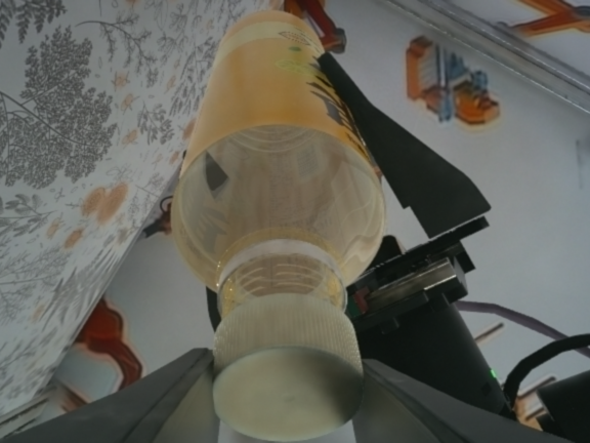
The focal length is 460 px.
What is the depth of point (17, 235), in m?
0.325
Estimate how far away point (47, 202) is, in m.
0.338
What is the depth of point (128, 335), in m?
0.627
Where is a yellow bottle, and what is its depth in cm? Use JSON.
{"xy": [271, 173], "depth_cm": 11.2}
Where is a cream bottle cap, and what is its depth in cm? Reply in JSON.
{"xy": [297, 390], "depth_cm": 8.6}
